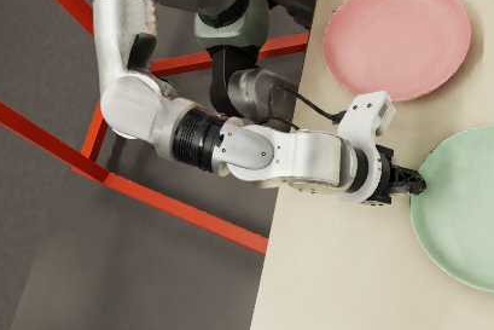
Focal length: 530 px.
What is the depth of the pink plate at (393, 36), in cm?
69.4
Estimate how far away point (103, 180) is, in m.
1.57
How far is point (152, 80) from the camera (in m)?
0.53
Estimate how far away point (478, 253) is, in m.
0.58
